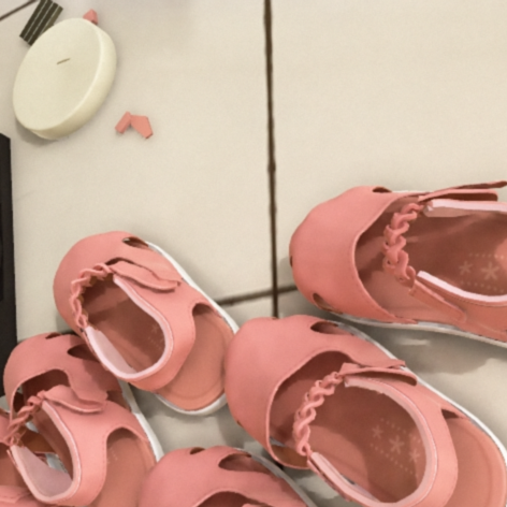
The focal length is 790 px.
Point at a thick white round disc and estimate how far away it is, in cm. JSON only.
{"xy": [68, 57], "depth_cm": 58.8}
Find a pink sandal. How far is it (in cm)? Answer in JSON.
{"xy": [492, 272], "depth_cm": 34.7}
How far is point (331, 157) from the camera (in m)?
0.437
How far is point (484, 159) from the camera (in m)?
0.383
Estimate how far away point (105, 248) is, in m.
0.466
